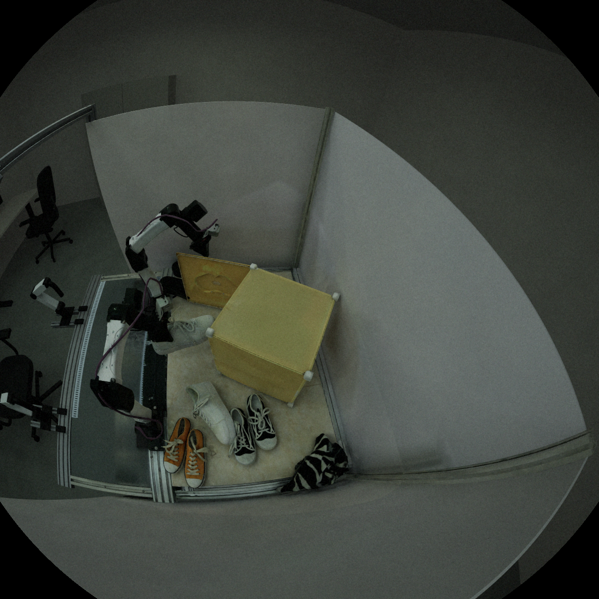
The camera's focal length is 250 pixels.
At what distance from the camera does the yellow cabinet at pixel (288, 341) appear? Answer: ~31.7 inches
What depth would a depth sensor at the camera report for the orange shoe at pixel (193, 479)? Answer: ~27.6 inches
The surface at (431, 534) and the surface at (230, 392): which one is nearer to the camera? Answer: the surface at (431, 534)
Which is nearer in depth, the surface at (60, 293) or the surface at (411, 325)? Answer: the surface at (411, 325)
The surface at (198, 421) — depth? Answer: ~35.0 inches
